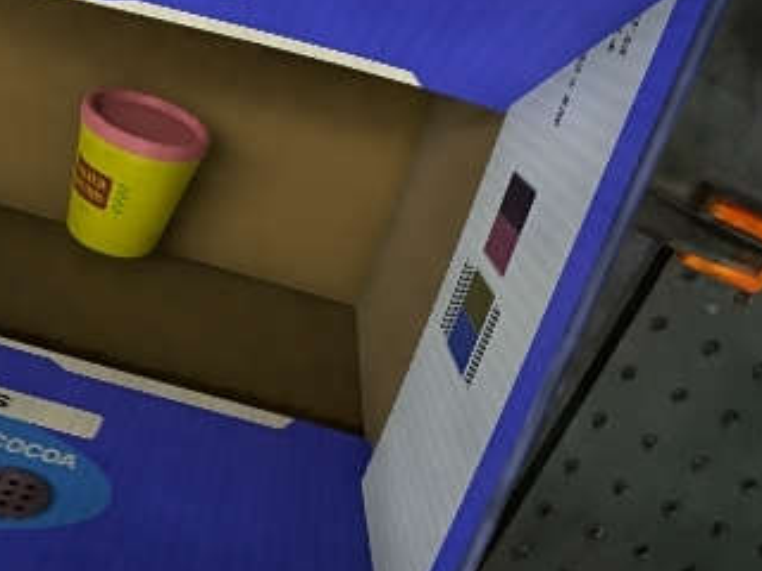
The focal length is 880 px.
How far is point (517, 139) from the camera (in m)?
0.202
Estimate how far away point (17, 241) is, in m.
0.350
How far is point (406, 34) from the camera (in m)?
0.191
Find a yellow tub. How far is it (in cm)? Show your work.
Position in the image: (108, 189)
Endpoints: (73, 181), (171, 213)
Span in the image = sqrt((171 - 73)**2 + (213 - 181)**2) = 103 px
Physical span ~ 4.0 cm
Distance = focal length * physical span / span in the image = 880 * 4.0 / 103 = 34.2 cm
